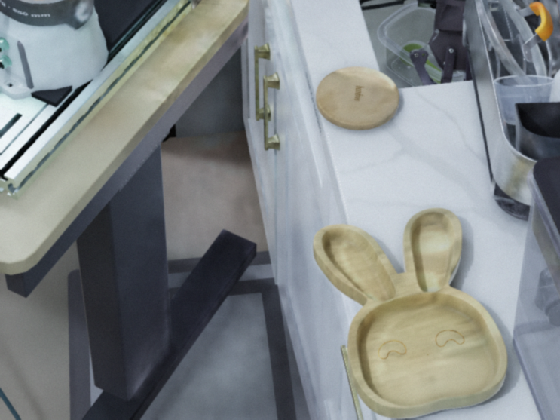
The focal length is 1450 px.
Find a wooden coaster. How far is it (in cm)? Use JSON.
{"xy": [341, 104], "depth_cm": 167.5}
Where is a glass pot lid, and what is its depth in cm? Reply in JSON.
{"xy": [510, 25], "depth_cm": 159.3}
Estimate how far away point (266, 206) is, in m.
2.52
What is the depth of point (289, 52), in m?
2.01
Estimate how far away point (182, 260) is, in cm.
268.5
